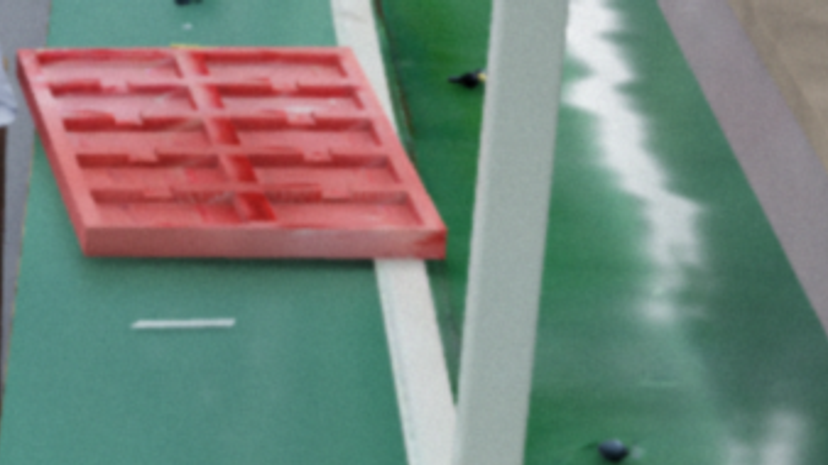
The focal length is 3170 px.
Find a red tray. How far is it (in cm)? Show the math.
Position in the image: (324, 172)
Endpoints: (46, 152), (406, 152)
Apparent size = 406 − 46 = 360 px
True size ≈ 31.3 cm
Distance = focal length × true size / apparent size = 3170 × 31.3 / 360 = 275.6 cm
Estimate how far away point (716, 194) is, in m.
2.85
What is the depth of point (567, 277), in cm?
261.7
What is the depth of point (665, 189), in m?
2.85
